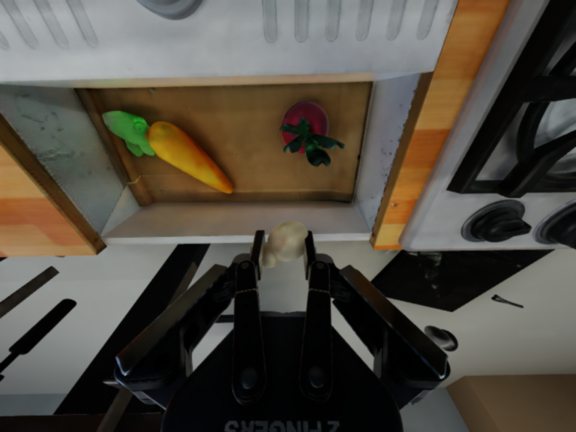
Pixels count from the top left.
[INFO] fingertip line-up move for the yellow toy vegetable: Left 12.6 centimetres / up 6.5 centimetres.
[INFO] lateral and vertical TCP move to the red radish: Right 0.9 centimetres / up 8.7 centimetres.
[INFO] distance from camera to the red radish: 12.8 centimetres.
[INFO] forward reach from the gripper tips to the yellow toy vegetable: 8.3 centimetres.
